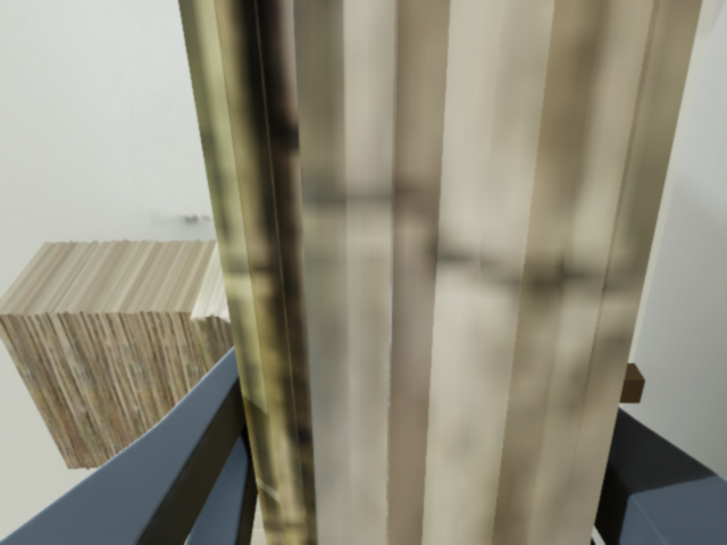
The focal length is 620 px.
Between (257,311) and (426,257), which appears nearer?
(426,257)

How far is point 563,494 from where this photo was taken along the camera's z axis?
61 millimetres

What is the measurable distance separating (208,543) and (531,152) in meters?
0.08

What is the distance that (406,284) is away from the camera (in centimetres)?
5.1

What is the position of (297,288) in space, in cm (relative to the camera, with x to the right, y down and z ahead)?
(-0.9, 0.2, 8.5)

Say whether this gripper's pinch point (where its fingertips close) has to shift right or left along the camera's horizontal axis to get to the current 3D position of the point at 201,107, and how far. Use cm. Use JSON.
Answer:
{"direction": "left", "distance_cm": 2.2}

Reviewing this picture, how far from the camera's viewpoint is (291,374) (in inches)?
3.67

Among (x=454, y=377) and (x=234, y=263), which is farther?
(x=234, y=263)

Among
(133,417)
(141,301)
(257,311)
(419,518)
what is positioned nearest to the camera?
(419,518)

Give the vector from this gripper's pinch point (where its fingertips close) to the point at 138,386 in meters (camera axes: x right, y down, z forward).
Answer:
(-0.334, 0.152, 0.793)

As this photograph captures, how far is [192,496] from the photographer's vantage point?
76 mm

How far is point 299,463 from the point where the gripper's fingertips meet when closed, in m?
0.03

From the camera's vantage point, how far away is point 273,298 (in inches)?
3.37

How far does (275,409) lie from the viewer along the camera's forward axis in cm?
9.7

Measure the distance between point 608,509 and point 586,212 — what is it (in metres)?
0.04

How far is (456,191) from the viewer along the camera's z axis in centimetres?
4.6

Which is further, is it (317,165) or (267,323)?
(267,323)

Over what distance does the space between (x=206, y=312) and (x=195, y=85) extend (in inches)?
19.65

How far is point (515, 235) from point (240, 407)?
6.3 cm

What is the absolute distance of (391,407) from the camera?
56 mm

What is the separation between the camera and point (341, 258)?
0.161 ft

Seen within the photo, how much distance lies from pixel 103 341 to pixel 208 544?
0.83 m

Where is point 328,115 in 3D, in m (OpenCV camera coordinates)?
(-0.002, -0.011, 0.044)

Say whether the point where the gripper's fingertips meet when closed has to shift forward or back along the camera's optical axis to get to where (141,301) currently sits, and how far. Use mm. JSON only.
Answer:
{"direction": "forward", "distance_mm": 723}

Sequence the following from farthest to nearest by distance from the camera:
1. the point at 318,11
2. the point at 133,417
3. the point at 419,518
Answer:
the point at 133,417, the point at 419,518, the point at 318,11

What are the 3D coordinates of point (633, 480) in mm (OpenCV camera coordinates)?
(28, 22, 65)
